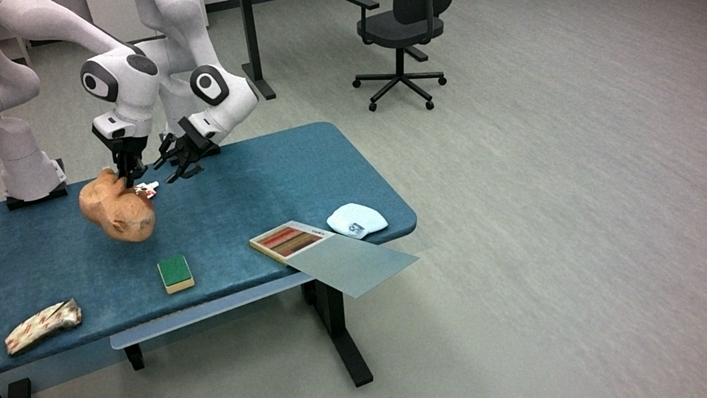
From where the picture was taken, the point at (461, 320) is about 7.6 ft away.
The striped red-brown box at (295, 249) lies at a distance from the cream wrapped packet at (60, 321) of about 1.9 ft.
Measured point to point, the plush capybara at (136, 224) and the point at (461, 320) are 4.5 ft apart.
